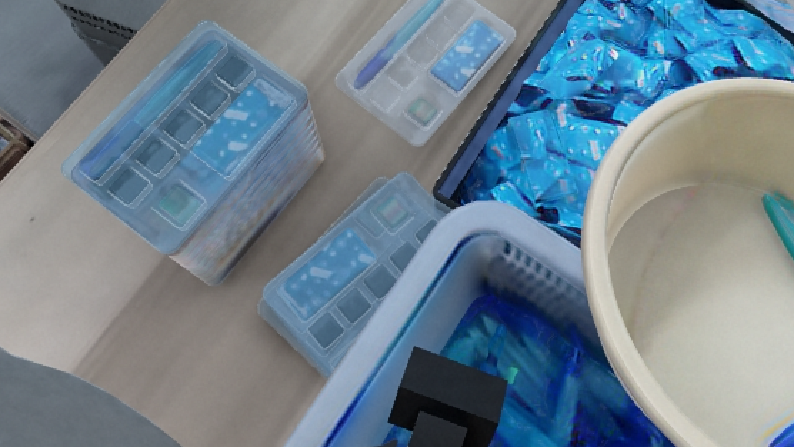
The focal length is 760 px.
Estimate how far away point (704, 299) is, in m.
0.523
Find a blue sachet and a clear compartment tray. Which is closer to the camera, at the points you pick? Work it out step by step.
Blue sachet: pixel (521, 134), depth ≈ 59.6 cm
Clear compartment tray: pixel (387, 74), depth ≈ 70.6 cm
Comparison: 59.6 < 70.6
Closer to the camera: blue sachet
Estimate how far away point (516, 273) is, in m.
0.568
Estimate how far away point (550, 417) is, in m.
0.574
